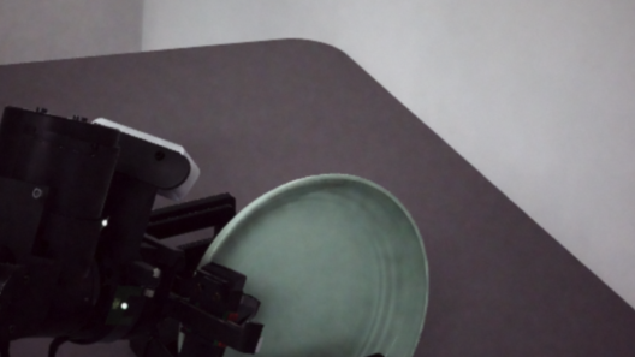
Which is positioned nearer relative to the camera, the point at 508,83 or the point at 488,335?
the point at 488,335

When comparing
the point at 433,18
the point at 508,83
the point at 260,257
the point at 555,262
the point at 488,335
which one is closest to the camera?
the point at 260,257

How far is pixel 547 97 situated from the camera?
1.084m

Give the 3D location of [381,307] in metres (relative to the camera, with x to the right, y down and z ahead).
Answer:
(0.046, 0.091, 0.841)

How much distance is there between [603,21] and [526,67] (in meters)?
0.118

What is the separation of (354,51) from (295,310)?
2.126 feet

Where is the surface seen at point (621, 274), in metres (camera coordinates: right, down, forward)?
(0.262, 0.083, 1.030)

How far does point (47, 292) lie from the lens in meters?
0.570

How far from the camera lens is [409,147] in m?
1.222

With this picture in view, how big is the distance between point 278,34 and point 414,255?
31.30 inches

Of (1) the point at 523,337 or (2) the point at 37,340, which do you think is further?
(1) the point at 523,337

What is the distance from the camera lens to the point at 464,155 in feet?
4.003

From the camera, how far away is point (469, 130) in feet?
3.954

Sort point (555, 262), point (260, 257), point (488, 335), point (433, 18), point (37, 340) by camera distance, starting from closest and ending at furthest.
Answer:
point (260, 257), point (37, 340), point (488, 335), point (555, 262), point (433, 18)

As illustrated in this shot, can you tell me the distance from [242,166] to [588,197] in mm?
329

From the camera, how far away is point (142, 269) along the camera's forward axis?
635 millimetres

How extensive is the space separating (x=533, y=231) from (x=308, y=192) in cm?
39.1

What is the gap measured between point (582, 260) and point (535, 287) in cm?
7.3

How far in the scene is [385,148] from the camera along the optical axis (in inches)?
47.81

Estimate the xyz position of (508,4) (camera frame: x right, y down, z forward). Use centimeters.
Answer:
(17.8, -16.3, 111.5)

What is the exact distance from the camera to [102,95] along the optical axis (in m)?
1.251

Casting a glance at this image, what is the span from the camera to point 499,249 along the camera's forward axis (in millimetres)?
1073

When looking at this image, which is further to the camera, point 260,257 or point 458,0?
point 458,0
